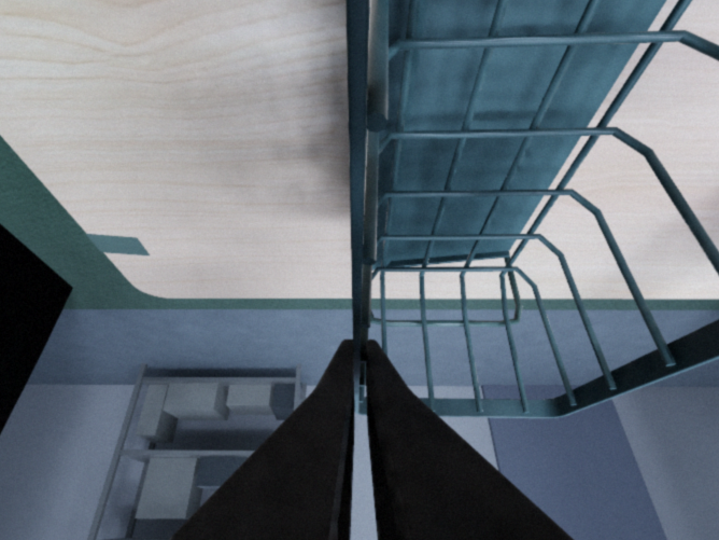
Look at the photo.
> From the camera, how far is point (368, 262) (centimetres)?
6.3
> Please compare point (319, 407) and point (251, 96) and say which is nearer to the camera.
point (319, 407)
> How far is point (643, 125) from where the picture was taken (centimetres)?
19.6
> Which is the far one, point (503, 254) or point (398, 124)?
point (503, 254)
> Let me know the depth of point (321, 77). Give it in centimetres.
16.8
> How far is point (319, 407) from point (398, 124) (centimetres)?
8.6
